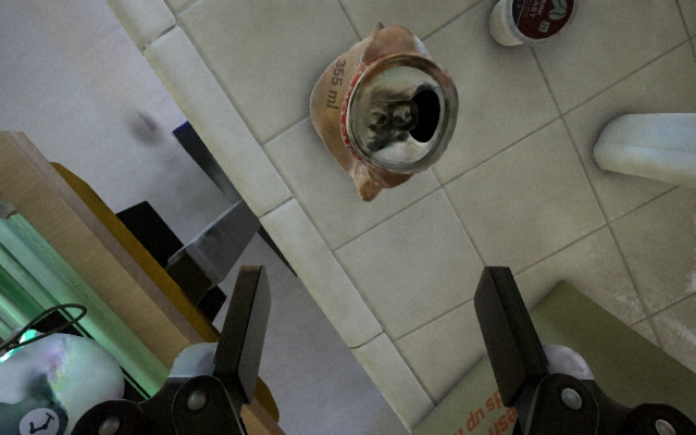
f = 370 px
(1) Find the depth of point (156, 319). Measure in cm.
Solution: 51.5
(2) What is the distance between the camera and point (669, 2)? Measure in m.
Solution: 0.286
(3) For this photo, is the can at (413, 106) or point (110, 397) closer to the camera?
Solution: can at (413, 106)
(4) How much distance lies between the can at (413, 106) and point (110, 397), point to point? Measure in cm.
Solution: 53.5
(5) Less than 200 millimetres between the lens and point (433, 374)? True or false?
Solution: false
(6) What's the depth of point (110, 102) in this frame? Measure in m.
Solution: 1.168
